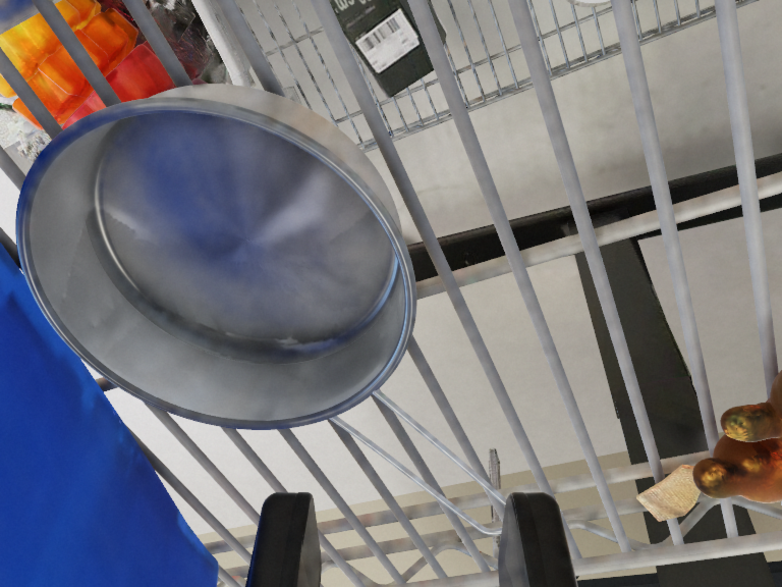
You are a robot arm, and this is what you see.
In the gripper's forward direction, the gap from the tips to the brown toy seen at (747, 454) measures 5.6cm.
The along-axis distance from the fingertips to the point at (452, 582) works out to 8.2cm.
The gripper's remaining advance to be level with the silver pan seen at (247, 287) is 8.9cm.
